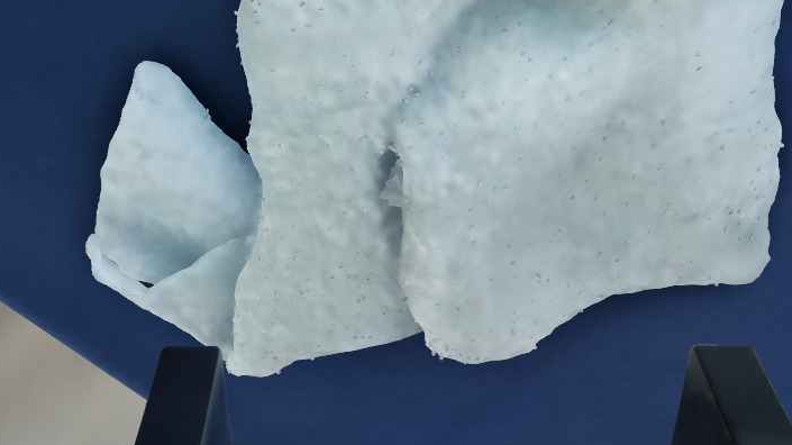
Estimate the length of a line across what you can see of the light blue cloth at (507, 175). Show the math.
True size ≈ 15.5 cm
Endpoints: (101, 175), (779, 175)
Size in the image = 779 - 101 = 678 px
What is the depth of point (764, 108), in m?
0.22
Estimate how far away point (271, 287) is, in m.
0.21
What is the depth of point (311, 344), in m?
0.23
